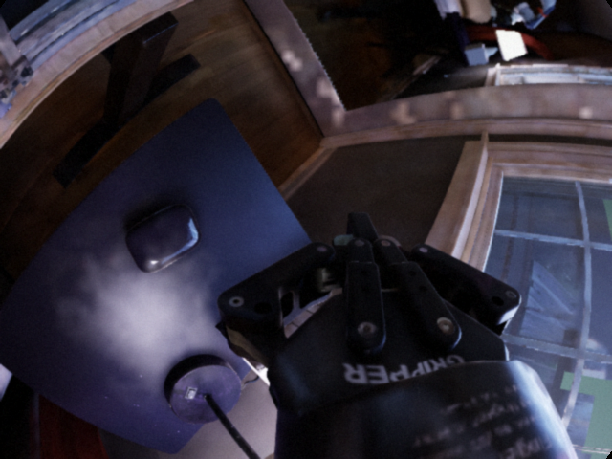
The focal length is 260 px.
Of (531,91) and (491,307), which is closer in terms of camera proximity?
(491,307)

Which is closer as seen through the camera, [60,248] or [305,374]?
[305,374]

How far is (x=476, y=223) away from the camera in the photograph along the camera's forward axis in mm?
544

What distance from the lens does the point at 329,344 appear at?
0.072 m

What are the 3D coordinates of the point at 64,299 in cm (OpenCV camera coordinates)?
(-28.6, 8.3, 20.6)

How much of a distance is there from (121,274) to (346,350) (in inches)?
11.87

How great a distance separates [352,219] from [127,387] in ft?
1.230

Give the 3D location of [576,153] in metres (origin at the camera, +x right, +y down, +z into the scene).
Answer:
(0.801, -0.225, 0.447)

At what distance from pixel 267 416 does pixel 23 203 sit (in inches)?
38.28

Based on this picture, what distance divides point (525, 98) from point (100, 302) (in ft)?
3.794

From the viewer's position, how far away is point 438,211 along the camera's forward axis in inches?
23.78

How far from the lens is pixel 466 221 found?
50.7 cm

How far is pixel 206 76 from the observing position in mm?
881

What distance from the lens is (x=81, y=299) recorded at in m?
0.222

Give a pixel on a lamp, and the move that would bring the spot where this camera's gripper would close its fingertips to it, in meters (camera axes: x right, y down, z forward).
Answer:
[210, 389], offset (-0.172, 0.237, 0.147)

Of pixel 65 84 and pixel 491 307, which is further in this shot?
pixel 65 84

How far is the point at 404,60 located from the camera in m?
0.774

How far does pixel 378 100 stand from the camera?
981 mm
